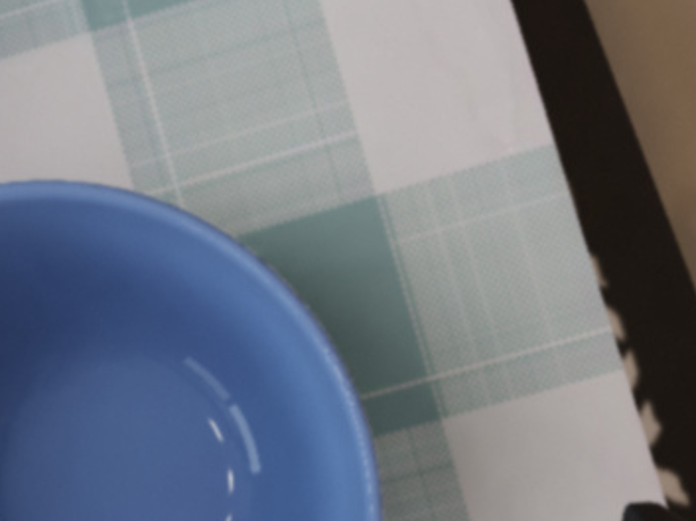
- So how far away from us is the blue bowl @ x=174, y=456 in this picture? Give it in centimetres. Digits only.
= 39.2
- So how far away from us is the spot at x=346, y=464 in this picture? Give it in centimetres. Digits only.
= 32.0
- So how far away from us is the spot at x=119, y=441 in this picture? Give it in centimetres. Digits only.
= 39.4
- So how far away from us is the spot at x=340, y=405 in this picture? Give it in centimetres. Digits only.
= 31.2
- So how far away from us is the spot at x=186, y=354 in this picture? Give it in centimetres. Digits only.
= 38.8
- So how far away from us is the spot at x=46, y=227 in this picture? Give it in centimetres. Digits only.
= 33.4
